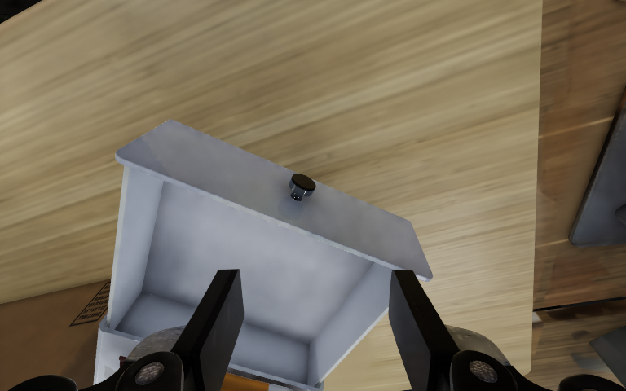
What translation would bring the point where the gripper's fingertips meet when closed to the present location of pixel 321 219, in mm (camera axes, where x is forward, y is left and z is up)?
(38, -4, 22)

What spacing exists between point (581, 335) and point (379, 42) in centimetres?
61.9

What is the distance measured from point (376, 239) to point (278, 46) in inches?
7.23

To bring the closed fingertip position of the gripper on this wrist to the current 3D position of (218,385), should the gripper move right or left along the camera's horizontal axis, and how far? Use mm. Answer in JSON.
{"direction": "left", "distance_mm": 27}

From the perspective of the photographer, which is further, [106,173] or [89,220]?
[89,220]

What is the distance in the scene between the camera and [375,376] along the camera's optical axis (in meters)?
0.494

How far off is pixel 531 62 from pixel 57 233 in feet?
1.776

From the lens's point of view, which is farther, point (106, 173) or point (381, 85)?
point (106, 173)

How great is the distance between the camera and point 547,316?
0.497 meters

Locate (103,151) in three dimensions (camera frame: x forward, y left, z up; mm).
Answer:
(296, 219, 46)

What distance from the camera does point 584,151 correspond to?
0.362 meters

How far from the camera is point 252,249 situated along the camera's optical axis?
0.669ft

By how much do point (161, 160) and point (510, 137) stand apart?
0.964ft

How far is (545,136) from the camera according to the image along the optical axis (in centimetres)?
35.5

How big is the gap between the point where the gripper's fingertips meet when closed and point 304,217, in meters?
0.040

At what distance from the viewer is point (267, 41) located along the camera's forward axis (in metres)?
0.237

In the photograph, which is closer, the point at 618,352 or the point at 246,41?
the point at 246,41

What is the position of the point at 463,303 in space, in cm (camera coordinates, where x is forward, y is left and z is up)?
(38.8, -20.6, -14.8)

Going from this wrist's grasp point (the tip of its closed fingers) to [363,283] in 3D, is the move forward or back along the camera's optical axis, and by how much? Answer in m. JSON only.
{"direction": "forward", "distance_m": 0.099}

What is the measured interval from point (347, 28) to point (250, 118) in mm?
115

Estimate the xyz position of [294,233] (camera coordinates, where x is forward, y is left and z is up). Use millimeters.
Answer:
(195, 13, -26)

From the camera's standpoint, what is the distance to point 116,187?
319 millimetres

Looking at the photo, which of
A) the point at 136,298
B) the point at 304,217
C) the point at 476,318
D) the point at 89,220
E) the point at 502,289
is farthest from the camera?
the point at 476,318

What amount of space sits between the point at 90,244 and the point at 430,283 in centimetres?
44.3

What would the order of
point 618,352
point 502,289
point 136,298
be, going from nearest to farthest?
point 136,298, point 502,289, point 618,352

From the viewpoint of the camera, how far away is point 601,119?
0.342 metres

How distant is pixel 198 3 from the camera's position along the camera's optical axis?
0.226m
